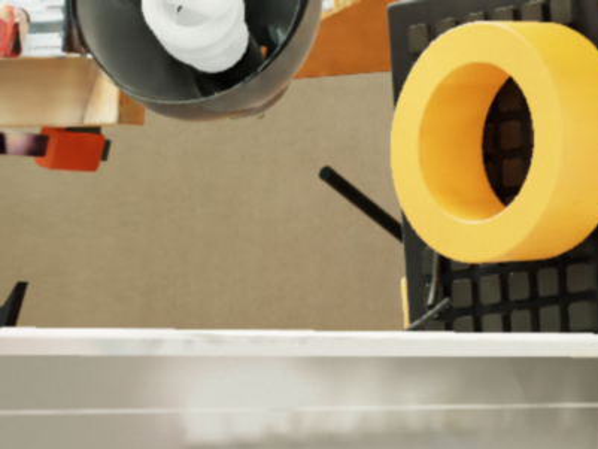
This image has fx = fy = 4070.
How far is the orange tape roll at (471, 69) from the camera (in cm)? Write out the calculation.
Real span ≈ 11.6 cm
Edges: (507, 22), (507, 261)
Apparent span = 261 - 22 = 239 px
Depth = focal length * real span / apparent span = 4070 * 11.6 / 239 = 197.5 cm
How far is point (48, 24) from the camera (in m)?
2.811
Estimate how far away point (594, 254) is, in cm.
201.0
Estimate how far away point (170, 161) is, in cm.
374.7
